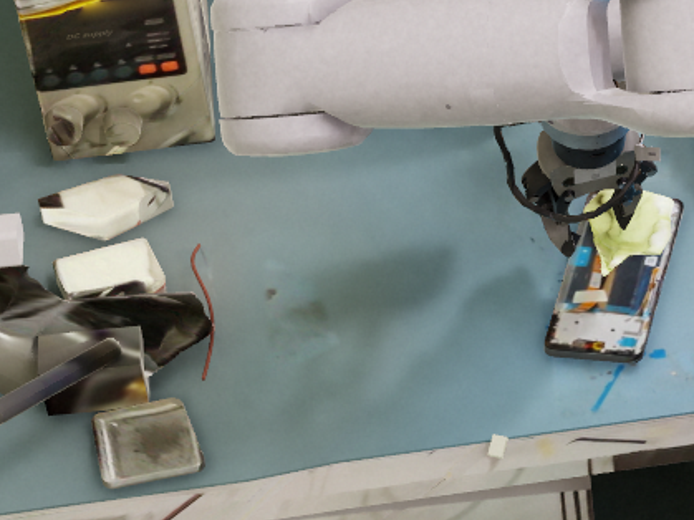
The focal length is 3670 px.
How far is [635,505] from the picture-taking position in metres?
3.696

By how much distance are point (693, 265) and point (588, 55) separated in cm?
58.7

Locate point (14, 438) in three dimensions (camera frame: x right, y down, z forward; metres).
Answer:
(-0.259, 0.139, 2.858)

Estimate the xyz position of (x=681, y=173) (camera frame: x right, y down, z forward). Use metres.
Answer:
(0.271, -0.071, 2.970)

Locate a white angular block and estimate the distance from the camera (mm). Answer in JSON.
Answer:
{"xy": [126, 204], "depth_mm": 2971}

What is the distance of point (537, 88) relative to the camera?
234.6 centimetres

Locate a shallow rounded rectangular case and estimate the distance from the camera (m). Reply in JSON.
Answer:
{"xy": [123, 441], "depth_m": 2.831}

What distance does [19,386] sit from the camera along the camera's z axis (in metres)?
2.877

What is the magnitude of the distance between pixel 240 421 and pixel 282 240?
0.189 m

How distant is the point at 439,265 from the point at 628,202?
0.578 ft

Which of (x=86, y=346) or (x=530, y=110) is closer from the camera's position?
(x=530, y=110)

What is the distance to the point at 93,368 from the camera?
2813 millimetres

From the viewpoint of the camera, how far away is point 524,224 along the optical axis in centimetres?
295.1

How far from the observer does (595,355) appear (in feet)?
9.317

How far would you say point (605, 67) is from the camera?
2.387m

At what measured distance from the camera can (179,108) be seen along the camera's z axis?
3.018 meters

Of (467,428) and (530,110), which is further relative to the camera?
(467,428)

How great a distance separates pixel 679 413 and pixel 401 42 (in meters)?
0.554
